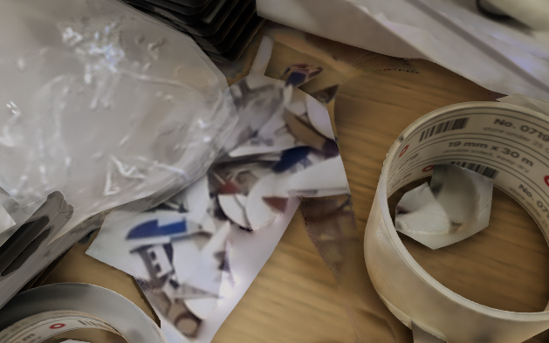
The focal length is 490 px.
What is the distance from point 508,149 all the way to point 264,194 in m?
0.113

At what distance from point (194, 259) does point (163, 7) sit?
0.144 meters

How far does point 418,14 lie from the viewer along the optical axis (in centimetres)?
24.8

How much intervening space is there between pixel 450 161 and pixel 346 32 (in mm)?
90

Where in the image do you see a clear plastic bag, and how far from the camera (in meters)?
(86, 92), 0.199 meters

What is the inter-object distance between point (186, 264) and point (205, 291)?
0.016 metres

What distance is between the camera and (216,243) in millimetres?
233

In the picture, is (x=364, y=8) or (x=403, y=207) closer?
(x=403, y=207)

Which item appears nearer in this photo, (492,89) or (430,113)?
(430,113)

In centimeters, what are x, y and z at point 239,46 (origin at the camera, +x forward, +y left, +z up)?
(28.8, 2.1, 7.4)

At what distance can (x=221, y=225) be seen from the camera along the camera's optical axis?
0.780 ft

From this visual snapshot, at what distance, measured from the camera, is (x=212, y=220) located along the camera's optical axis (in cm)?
23.9

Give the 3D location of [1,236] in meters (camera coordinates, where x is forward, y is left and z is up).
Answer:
(0.183, 0.103, -0.025)

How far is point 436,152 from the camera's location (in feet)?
0.749

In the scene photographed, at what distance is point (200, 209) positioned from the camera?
0.787ft

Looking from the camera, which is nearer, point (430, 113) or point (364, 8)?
point (430, 113)

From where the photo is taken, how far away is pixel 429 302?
179 millimetres

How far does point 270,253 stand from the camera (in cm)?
23.2

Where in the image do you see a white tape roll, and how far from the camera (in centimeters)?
(524,135), 20.8 centimeters
